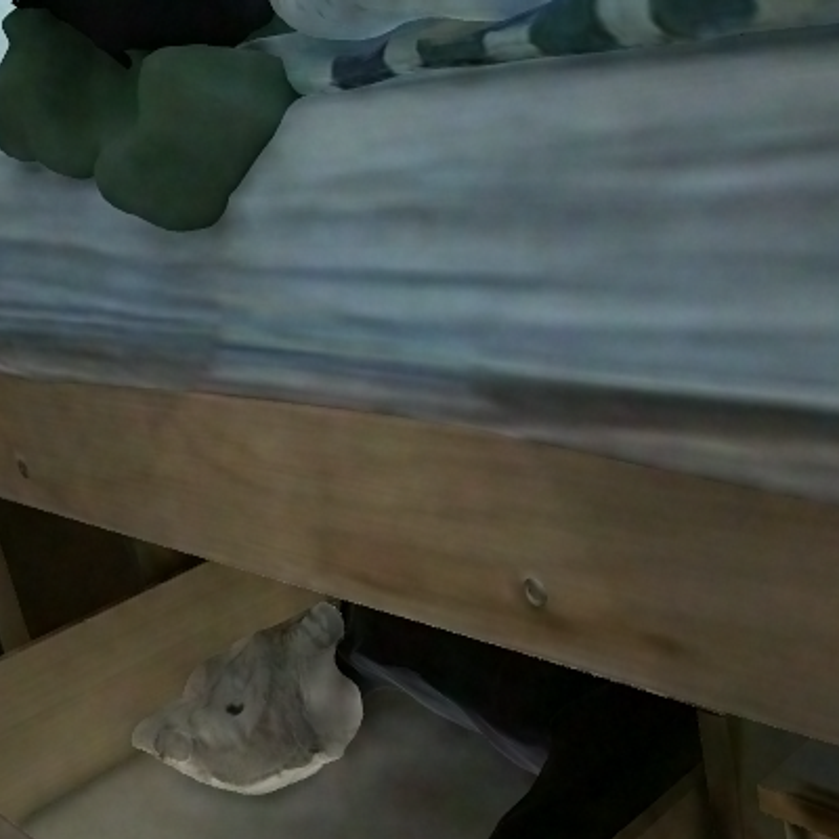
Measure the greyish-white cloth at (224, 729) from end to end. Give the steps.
Actual size ~ 16.8 cm
Edges: (159, 760), (344, 675)
Size in the image = sqrt((344 - 159)**2 + (760 - 675)**2) = 204 px
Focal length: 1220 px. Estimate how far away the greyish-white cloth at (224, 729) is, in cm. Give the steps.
Depth = focal length * actual size / size in the image = 1220 * 16.8 / 204 = 100.5 cm
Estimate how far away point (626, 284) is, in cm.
43.6
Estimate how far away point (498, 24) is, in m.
0.50
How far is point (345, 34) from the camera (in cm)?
56.2
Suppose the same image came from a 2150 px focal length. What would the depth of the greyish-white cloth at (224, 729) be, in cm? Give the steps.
Depth = focal length * actual size / size in the image = 2150 * 16.8 / 204 = 177.1 cm
